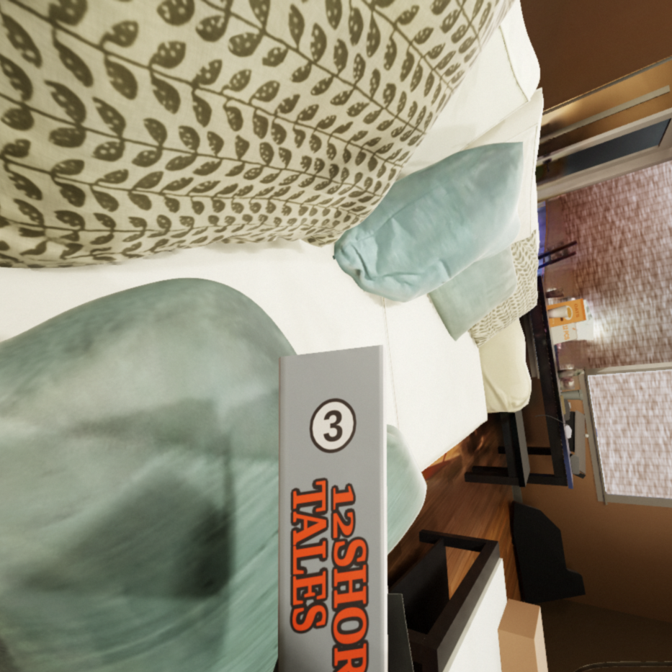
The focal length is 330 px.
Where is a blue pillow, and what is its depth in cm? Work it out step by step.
Position in the image: (436, 235)
Endpoints: (347, 274), (523, 173)
Size in the image = √((523 − 347)² + (274 − 173)²) = 203 px
Actual size ≈ 39.7 cm
Depth = focal length × actual size / size in the image = 330 × 39.7 / 203 = 64.5 cm
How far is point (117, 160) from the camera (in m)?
0.22
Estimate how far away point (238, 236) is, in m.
0.39
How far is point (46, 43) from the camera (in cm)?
16.7
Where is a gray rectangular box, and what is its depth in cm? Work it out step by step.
Position in the image: (351, 390)
Endpoints: (278, 517), (386, 517)
Size in the image = 386 − 278 = 108 px
Actual size ≈ 2.4 cm
Depth = focal length × actual size / size in the image = 330 × 2.4 / 108 = 7.3 cm
